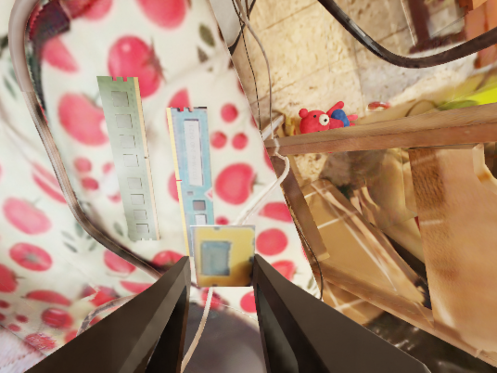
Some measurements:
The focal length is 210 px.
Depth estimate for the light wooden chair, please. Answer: 29.6 cm.
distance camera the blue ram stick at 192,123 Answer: 15.6 cm.
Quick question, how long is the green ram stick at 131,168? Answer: 12.8 cm.
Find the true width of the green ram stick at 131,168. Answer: 2.8 cm.
